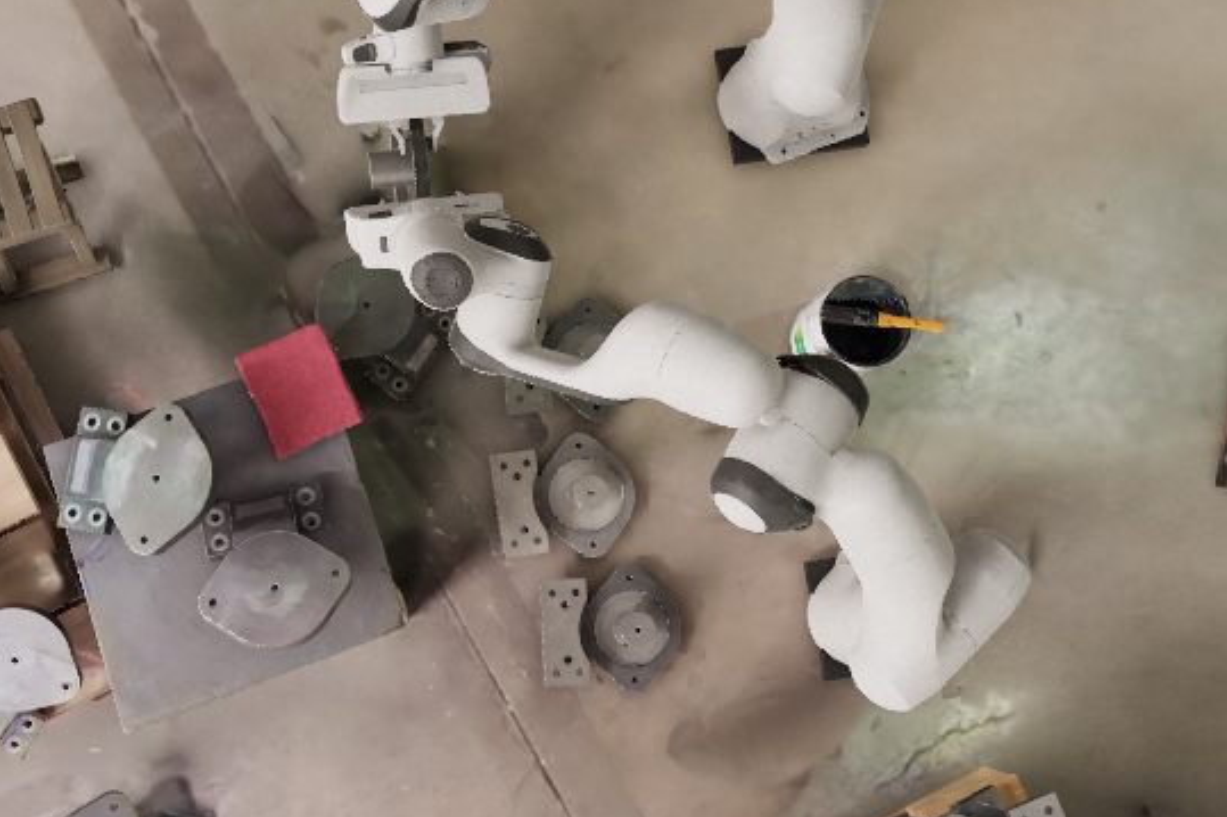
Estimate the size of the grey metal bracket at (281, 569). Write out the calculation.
True size ≈ 15.5 cm
Edge pixels: (205, 587), (338, 556)
Apparent size = √((338 − 205)² + (587 − 556)²) = 137 px
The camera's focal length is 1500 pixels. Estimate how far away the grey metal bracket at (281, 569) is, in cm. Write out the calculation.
Distance from the camera = focal length × true size ÷ apparent size = 1500 × 15.5 ÷ 137 = 169.7 cm
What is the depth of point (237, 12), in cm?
218.3
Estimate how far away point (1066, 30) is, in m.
2.270
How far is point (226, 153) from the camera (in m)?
2.160
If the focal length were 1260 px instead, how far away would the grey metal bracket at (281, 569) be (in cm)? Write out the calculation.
Distance from the camera = focal length × true size ÷ apparent size = 1260 × 15.5 ÷ 137 = 142.6 cm
